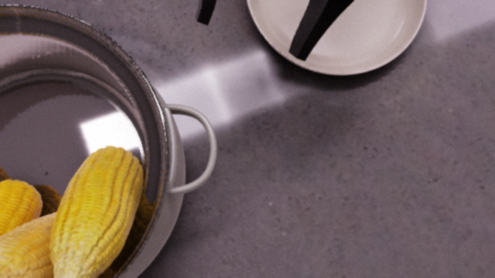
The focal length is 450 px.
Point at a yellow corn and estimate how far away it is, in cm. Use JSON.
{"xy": [102, 217], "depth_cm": 28.1}
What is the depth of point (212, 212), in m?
0.46
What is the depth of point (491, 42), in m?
0.51
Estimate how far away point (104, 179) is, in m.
0.32
